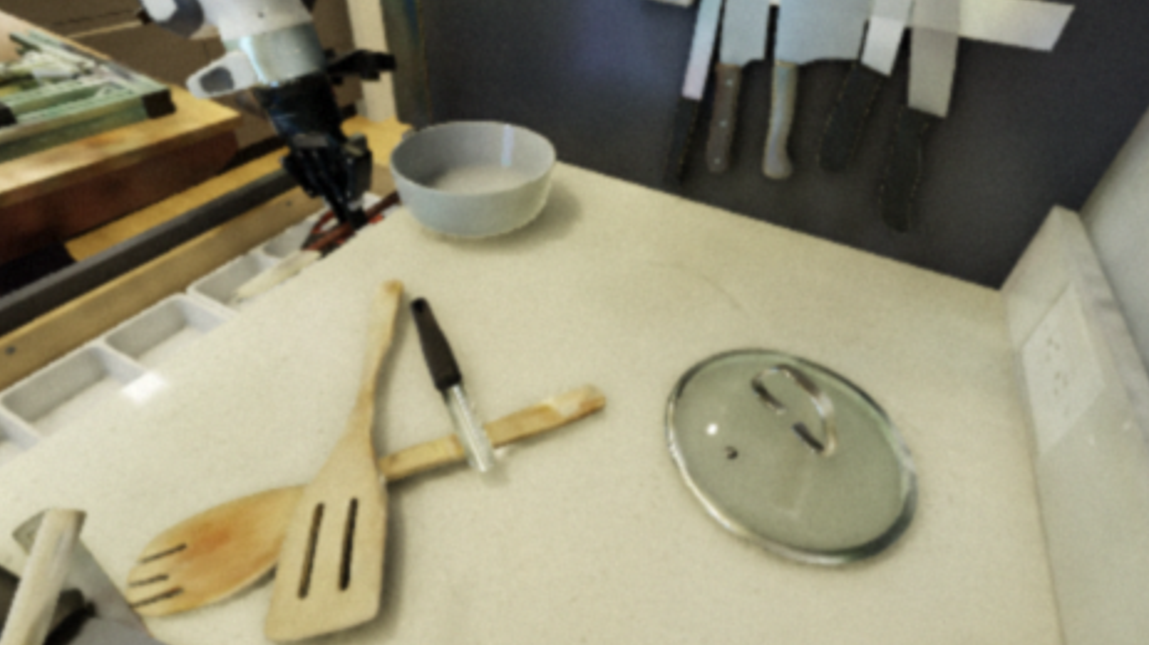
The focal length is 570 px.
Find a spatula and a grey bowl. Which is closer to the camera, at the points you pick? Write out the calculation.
Spatula: pixel (269, 281), depth ~ 59.2 cm
Grey bowl: pixel (452, 172), depth ~ 70.3 cm
Depths: 59.2 < 70.3
Closer: spatula
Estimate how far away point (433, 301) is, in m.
0.527
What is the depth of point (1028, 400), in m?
0.461
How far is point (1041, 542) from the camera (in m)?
0.378
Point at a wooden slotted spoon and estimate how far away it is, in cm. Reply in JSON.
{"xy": [227, 549], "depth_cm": 33.2}
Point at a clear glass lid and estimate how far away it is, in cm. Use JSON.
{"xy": [797, 455], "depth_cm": 39.2}
